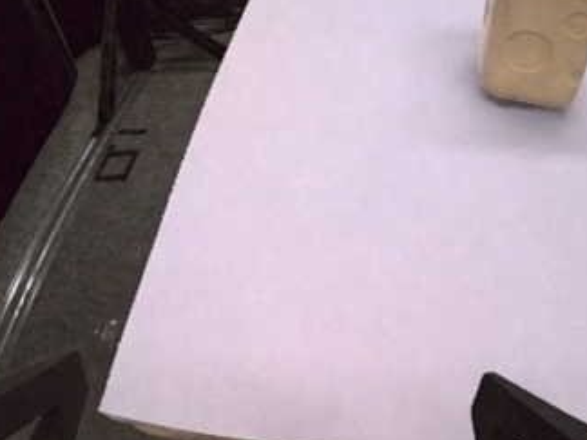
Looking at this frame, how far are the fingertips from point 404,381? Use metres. Measured from the fingertips, point 404,381 is 0.130 m away.
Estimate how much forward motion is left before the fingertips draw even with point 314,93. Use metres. Counting only the direction the gripper points, point 314,93 is ahead of the jaw tips by 0.286 m.
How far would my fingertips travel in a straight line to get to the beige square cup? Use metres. From the fingertips, the distance to the beige square cup comes to 0.298 m.
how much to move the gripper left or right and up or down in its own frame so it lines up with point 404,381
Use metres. In the end effector's frame, pointing the fingers straight at point 404,381 calls for a shift of 0.057 m right and 0.079 m down.
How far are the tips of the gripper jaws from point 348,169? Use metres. Measured from the fingertips, point 348,169 is 0.216 m away.
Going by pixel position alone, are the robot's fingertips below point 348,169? Yes.
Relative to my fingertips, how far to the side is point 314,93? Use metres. Relative to the jaws, the side-to-side position of point 314,93 is 0.014 m right.
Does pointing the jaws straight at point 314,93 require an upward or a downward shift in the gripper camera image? To line up on point 314,93, the camera view shows the gripper should go up.
